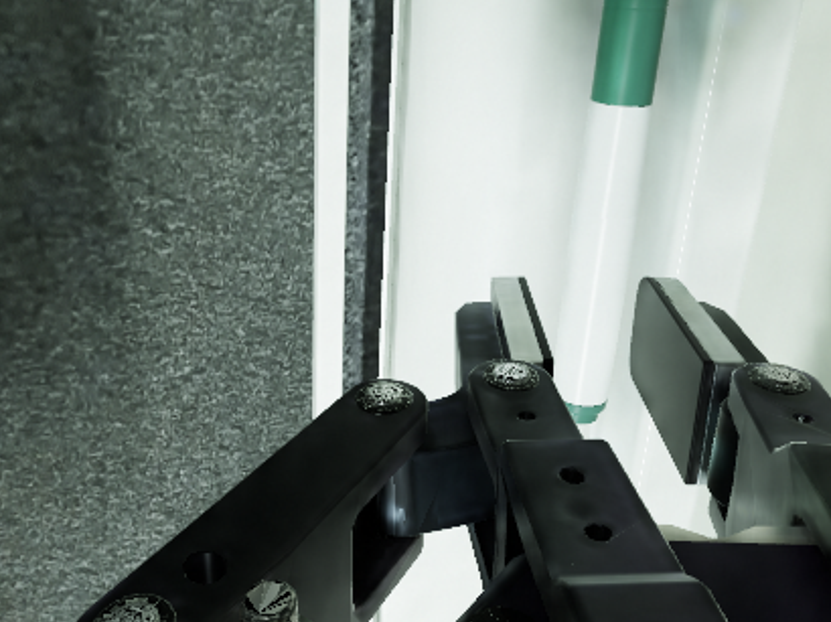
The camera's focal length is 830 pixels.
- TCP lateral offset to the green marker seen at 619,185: Right 0.023m.
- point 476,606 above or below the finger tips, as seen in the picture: Below.
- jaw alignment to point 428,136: Left 0.028m, up 0.022m.
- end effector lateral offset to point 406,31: Left 0.034m.
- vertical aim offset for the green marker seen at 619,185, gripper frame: Up 0.009m.
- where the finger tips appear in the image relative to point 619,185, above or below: Below.
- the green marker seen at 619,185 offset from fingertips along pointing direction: 0.065m.
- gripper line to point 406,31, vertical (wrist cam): Up 0.049m.
